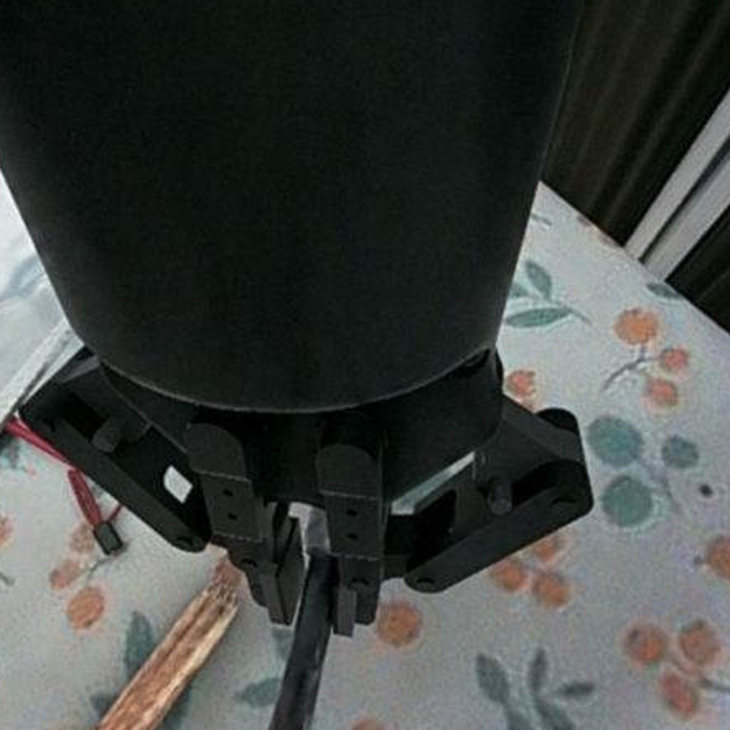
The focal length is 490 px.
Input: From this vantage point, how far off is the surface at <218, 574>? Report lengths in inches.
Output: 10.4 inches.
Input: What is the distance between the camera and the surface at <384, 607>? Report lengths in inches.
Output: 9.9 inches.
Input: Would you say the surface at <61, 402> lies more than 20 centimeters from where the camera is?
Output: No.
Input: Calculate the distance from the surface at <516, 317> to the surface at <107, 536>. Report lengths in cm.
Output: 29.0 centimeters.
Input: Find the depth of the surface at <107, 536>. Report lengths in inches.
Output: 10.6 inches.
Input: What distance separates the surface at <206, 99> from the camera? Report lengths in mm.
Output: 42 millimeters.
